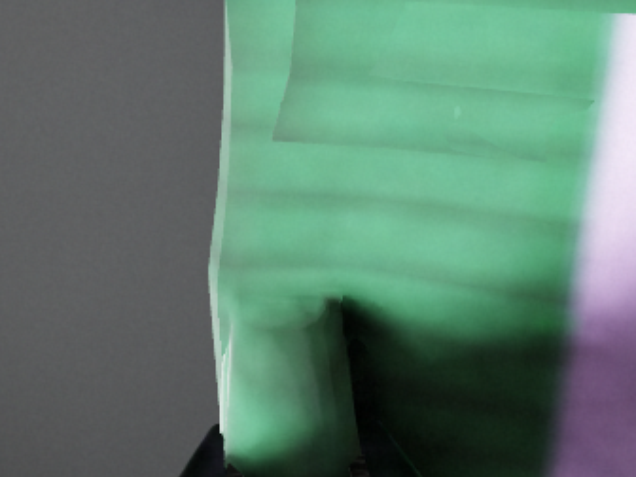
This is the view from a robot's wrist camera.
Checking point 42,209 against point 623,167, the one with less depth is point 623,167.
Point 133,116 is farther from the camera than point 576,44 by 121.1 cm.
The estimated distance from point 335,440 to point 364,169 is 2.3 cm.
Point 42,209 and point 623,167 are 135.3 cm apart.
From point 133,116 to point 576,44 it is 125.4 cm.
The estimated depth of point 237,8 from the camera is 7.6 cm.
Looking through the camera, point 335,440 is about 7.8 cm away.
